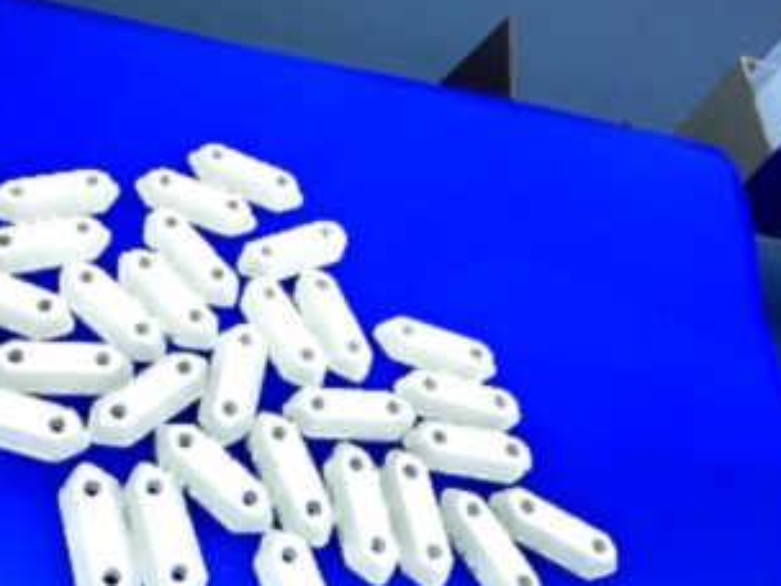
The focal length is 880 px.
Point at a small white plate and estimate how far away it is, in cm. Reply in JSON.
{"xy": [466, 507], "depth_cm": 20.1}
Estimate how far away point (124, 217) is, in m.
0.228
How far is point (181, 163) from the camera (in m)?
0.242
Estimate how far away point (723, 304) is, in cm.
26.6
